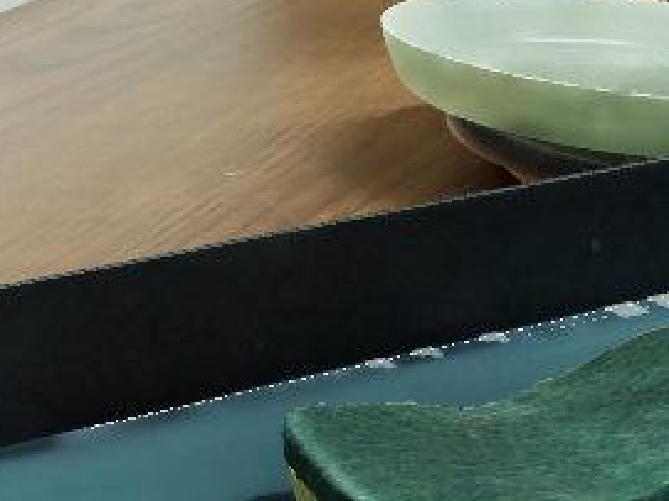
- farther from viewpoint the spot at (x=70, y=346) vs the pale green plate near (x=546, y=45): The pale green plate near (x=546, y=45)
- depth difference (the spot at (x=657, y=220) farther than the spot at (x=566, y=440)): 120 millimeters
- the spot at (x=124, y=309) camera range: 434 millimeters
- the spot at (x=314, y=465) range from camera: 354 millimeters
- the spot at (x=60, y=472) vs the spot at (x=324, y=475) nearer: The spot at (x=324, y=475)
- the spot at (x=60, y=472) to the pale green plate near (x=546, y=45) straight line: 378 millimeters
